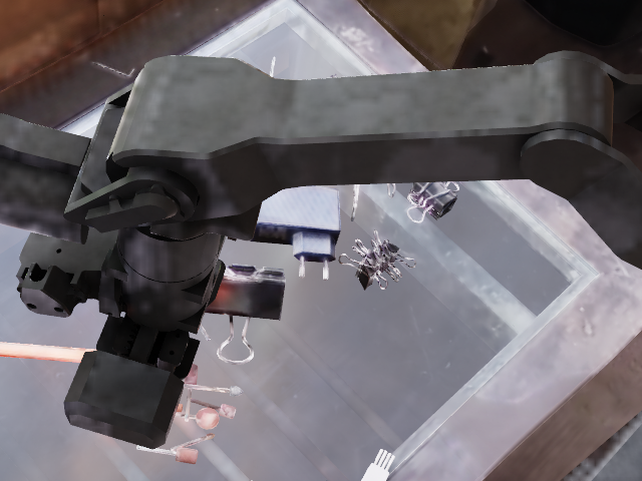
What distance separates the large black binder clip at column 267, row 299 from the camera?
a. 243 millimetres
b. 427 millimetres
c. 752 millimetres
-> c
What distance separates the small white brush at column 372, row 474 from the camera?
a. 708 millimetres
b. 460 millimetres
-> a
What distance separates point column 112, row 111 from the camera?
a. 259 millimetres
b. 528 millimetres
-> b
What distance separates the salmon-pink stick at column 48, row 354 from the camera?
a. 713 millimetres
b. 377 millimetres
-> a
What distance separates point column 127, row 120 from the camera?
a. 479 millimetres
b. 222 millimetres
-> a
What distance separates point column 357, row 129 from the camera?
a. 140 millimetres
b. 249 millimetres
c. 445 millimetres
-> c
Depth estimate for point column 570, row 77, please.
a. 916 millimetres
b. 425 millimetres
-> b
